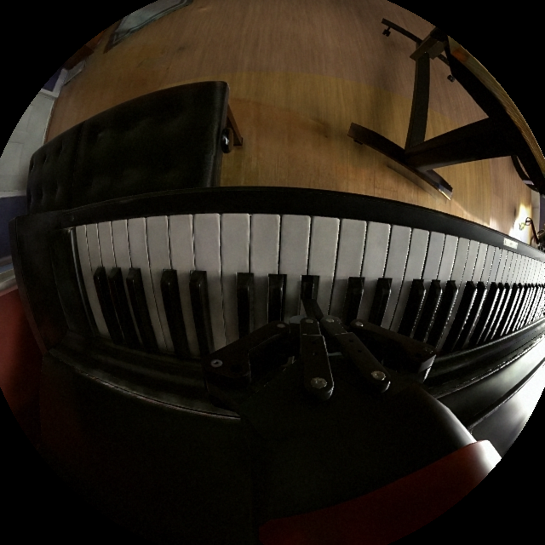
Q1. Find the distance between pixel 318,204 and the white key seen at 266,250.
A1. Approx. 6.1 centimetres

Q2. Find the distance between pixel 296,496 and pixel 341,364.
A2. Approx. 7.0 centimetres

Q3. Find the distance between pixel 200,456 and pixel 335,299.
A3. Approx. 17.9 centimetres

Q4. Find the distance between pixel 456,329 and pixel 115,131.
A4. Approx. 81.1 centimetres

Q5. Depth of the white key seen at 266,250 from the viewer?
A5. Approx. 15.9 centimetres

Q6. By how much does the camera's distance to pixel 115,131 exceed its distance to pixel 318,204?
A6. Approx. 17.2 centimetres

